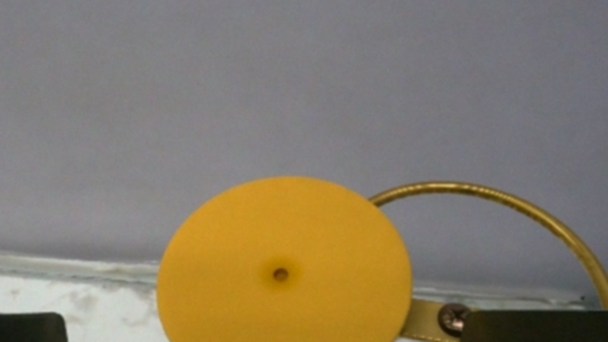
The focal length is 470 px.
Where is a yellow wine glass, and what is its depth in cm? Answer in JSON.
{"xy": [333, 261], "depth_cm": 14.3}
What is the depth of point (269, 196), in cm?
16.4
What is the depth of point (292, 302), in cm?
13.6
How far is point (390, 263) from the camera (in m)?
0.137
